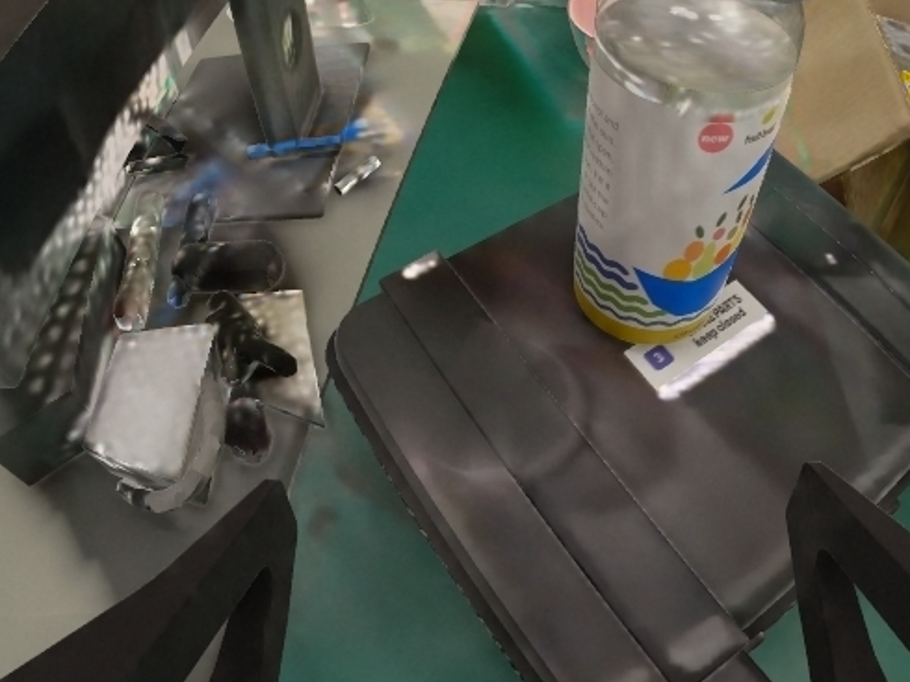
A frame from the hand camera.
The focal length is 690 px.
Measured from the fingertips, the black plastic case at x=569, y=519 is 132 millimeters away.
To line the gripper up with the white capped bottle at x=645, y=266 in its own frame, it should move 39 millimeters right and 32 millimeters down.
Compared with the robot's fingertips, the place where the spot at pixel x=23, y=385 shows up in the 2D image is higher.
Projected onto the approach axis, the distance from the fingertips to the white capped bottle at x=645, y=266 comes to 131 millimeters.
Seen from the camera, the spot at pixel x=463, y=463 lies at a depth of 248 millimeters.
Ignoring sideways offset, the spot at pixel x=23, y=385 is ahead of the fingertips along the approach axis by 178 millimeters.
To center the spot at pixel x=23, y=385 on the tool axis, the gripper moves 309 millimeters left and 145 millimeters down.
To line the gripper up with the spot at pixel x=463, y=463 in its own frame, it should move 26 millimeters left and 100 millimeters down.
